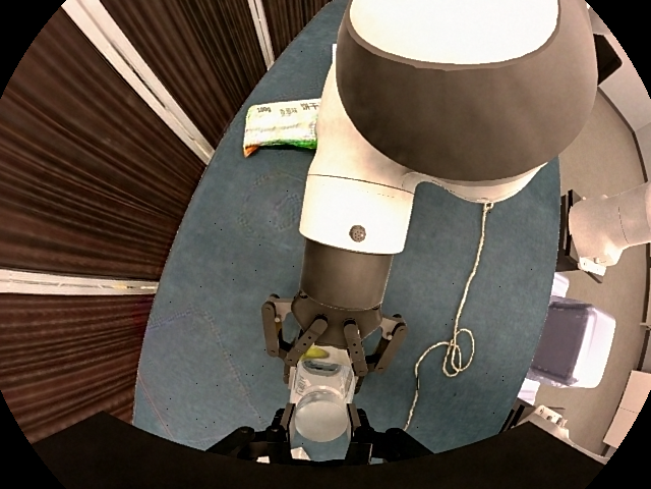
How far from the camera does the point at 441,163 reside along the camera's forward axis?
6.4 cm

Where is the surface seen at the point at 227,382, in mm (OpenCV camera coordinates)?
(-155, 218, 324)

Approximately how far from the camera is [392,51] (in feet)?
0.15

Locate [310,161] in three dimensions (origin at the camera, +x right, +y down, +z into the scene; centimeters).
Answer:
(-2.3, -13.2, 37.5)

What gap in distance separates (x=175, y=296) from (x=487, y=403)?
583 mm

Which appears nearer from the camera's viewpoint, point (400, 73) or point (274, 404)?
point (400, 73)

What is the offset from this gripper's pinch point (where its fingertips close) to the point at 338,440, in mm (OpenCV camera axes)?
(24, 185, 152)

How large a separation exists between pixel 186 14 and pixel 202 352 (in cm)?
86.2

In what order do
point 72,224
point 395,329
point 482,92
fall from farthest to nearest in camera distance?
point 72,224
point 395,329
point 482,92

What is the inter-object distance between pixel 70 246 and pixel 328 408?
75.6 centimetres

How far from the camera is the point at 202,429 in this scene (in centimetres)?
30.9

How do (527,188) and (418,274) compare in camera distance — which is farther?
(527,188)

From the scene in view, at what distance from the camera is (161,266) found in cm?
89.4

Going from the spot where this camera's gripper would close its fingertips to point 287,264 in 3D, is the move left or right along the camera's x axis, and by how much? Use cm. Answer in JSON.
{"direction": "left", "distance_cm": 5.2}

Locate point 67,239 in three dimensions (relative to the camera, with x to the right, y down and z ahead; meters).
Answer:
(-0.692, -0.012, 0.396)

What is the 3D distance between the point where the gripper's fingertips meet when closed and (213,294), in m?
0.26

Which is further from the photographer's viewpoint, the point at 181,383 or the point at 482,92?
the point at 181,383

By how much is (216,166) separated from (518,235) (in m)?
0.56

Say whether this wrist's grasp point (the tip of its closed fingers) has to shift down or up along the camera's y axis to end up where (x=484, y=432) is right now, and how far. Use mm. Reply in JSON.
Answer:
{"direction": "down", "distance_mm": 231}

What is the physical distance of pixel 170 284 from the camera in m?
0.34

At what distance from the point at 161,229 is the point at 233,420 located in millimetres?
776

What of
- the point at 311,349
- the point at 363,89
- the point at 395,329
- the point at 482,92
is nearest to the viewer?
the point at 482,92

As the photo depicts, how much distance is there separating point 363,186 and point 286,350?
170 mm

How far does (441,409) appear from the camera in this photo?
317 millimetres

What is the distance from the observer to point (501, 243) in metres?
0.36

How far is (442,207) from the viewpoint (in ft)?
1.20

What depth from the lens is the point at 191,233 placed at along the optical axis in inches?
14.08
